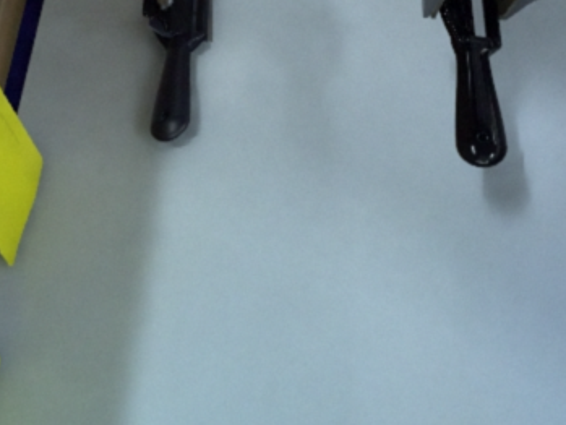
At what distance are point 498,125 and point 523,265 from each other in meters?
0.082

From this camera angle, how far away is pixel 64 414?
24.50 inches

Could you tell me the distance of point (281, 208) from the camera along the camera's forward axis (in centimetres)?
68.9

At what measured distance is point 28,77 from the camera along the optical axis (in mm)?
757

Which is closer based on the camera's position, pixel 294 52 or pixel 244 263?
pixel 244 263

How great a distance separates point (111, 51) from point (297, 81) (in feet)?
0.398

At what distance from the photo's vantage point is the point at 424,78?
0.738 metres

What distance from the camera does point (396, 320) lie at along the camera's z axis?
0.643 metres

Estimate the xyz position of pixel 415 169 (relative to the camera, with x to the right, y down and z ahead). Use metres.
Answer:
(0.076, -0.025, 0.699)

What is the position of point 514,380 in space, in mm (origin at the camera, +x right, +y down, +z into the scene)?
(117, 85, 620)

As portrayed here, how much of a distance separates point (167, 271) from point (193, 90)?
131 mm

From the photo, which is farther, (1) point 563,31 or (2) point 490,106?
(1) point 563,31

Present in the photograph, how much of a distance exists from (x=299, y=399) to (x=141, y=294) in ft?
0.350

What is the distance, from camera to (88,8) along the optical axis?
0.788m

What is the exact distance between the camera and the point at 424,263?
2.174 ft

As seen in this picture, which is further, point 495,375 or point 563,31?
point 563,31

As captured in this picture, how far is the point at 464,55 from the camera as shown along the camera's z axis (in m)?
0.649
